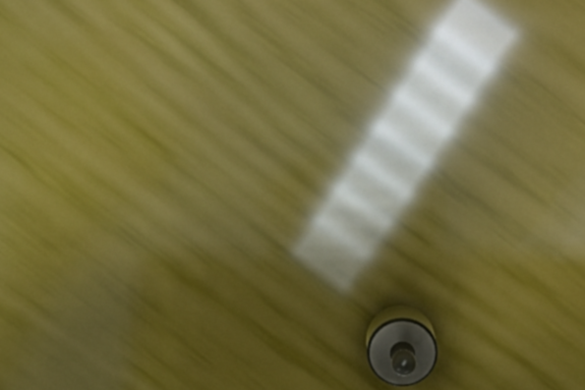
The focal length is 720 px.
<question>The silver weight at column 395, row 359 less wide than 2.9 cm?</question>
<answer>yes</answer>
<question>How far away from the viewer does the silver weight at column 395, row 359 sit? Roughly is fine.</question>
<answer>14 cm.</answer>
